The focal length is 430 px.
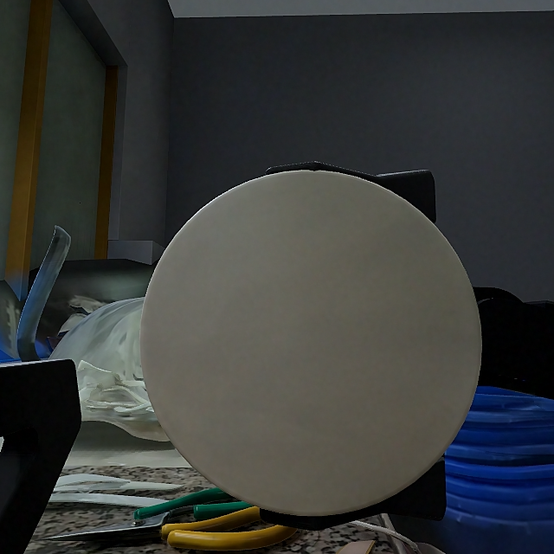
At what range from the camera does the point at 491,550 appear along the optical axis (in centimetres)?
61.2

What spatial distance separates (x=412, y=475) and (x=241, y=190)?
0.076m

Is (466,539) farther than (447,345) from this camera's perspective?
Yes

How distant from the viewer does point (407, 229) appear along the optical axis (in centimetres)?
10.2

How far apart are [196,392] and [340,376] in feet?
0.109

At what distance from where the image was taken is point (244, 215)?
103 mm

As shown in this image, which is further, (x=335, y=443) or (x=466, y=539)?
(x=466, y=539)

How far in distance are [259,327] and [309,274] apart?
17mm

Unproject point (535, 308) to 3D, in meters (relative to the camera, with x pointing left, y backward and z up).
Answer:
(-0.148, -0.245, -0.018)

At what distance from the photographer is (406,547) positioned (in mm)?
633

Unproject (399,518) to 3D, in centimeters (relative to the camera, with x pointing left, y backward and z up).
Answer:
(-21.9, -76.6, -43.2)

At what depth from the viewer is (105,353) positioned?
76.3 cm

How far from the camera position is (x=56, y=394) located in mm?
75

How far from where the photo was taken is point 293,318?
0.100m

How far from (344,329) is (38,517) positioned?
67mm

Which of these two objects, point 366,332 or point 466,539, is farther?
point 466,539

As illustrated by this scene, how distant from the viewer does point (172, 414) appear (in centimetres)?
9.7
